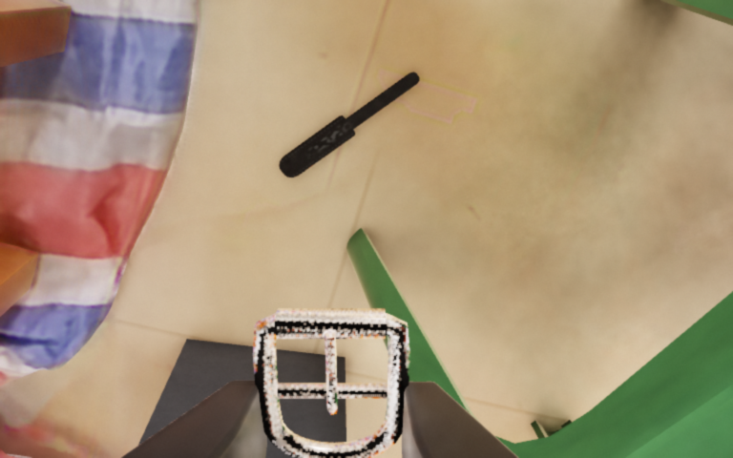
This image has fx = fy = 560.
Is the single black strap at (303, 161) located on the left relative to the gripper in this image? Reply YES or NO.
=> YES
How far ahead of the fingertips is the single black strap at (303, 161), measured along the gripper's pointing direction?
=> roughly 14.4in
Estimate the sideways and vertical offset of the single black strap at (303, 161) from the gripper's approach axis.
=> left 1.7in / down 1.0in
